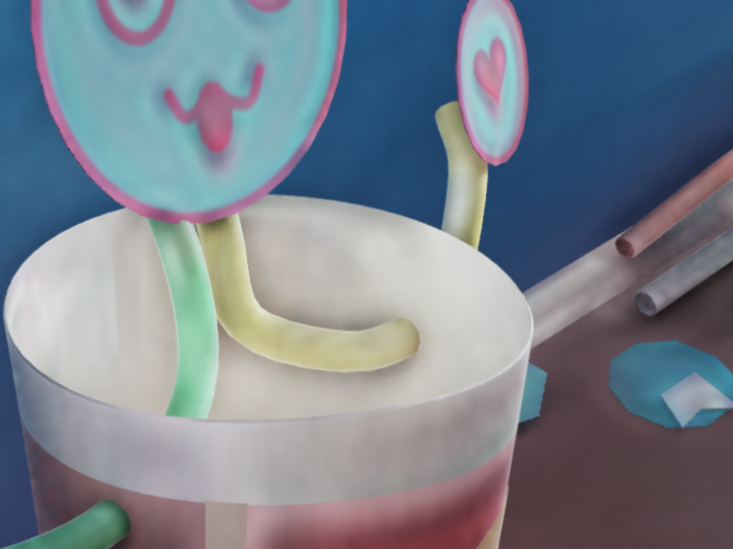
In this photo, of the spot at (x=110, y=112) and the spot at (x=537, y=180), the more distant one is the spot at (x=537, y=180).
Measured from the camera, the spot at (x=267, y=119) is 34.0 cm away.
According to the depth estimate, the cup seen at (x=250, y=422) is 30.6 cm from the camera.
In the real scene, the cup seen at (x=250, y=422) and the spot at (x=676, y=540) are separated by 14.6 cm, point to point.
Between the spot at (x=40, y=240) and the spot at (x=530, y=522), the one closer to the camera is the spot at (x=40, y=240).
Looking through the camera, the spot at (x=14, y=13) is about 34.5 cm away.
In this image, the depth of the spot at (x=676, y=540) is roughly 43.2 cm.
